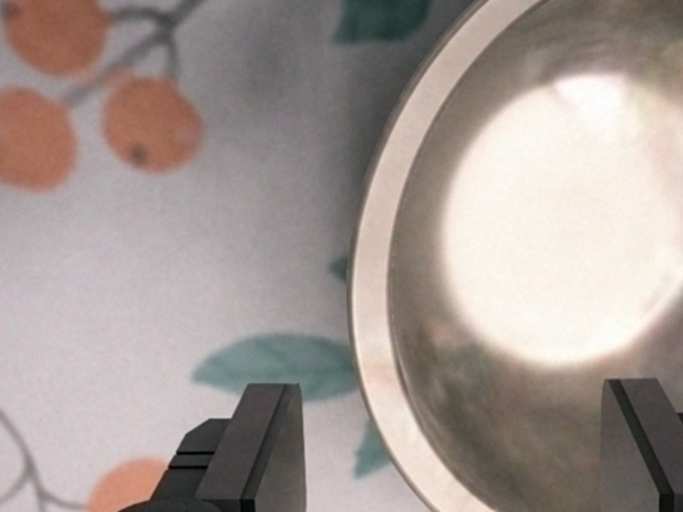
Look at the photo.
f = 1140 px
[INFO] viewer distance to the silver metal bowl at (639,138): 26 centimetres.
[INFO] camera depth of the surface at (65,488): 25 centimetres.
[INFO] distant one of the surface at (422,448), the surface at (574,283): The surface at (574,283).
[INFO] measured distance the surface at (574,283) to the silver metal bowl at (639,138): 4 centimetres.
[INFO] far object the surface at (187,43) vs the surface at (528,336): The surface at (528,336).
[INFO] camera-to-surface at (16,420) distance: 24 centimetres.
[INFO] range the surface at (65,488) to the surface at (528,336): 11 centimetres.
